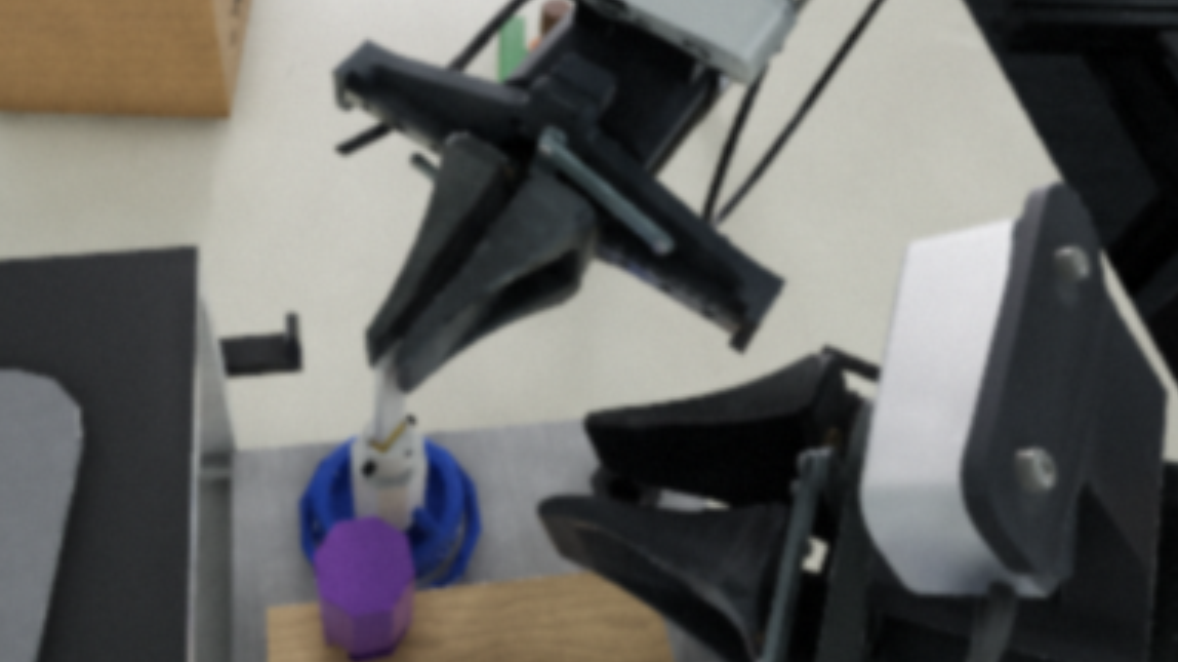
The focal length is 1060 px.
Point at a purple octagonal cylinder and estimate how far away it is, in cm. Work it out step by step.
Pixel: (361, 601)
Endpoints: (317, 596), (414, 582)
Size in pixels = √((414 − 317)² + (596 − 582)²) = 98 px
Physical size ≈ 2.7 cm
Distance = focal length × physical size ÷ size in pixels = 1060 × 2.7 ÷ 98 = 29.2 cm
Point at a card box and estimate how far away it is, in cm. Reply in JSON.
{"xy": [139, 47], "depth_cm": 57.2}
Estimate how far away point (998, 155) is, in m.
0.623
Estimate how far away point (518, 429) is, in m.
0.426
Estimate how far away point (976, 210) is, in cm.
59.4
